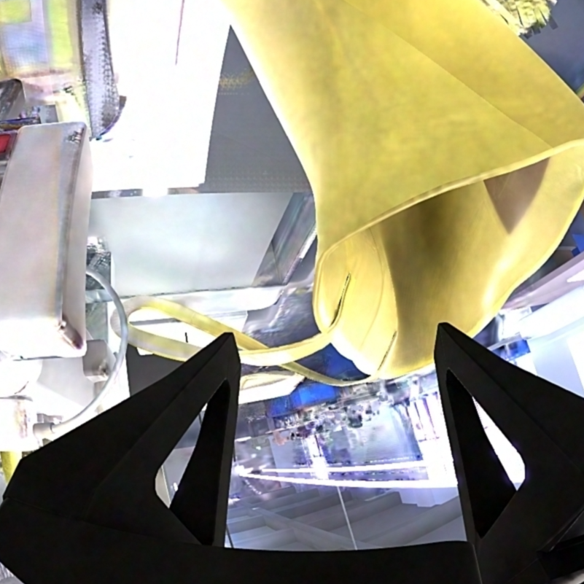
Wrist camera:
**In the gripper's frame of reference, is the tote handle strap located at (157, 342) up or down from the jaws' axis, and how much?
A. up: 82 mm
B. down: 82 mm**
B

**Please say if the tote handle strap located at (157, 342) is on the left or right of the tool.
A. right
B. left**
B

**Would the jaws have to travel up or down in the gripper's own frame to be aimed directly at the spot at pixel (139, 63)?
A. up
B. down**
A

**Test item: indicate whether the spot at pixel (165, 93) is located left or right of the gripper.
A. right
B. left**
B

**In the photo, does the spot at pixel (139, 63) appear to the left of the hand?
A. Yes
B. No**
A

